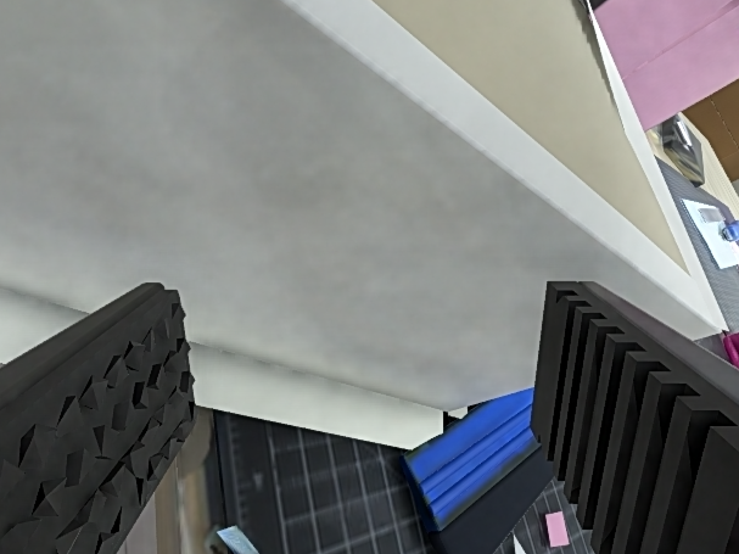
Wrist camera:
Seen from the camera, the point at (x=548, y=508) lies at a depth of 204 millimetres.
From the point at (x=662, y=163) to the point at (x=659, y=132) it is 155 millimetres.
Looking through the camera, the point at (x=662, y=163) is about 734 millimetres away.
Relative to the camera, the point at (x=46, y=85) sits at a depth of 60 millimetres.
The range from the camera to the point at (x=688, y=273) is 124 millimetres.
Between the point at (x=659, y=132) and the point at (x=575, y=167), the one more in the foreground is the point at (x=575, y=167).
